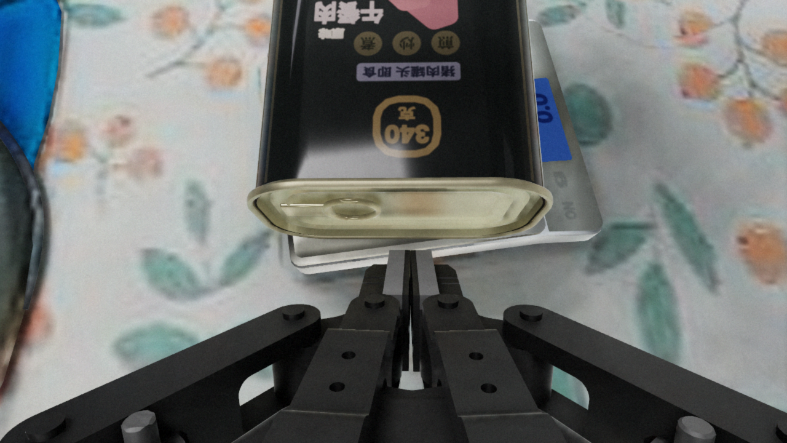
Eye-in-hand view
Input: aim check on the surface at 350,216, tolerance 0.01 m
Answer yes or no.
Output: no
Input: How far would my fingertips travel in a straight line to get to the surface at 297,79, in m?
Output: 0.073 m
Input: Guess how far the surface at 508,208 is from the lens. (in m)
Output: 0.158 m
Input: am I lined up on the surface at 508,208 to within 0.05 m
Answer yes or no.
Output: yes
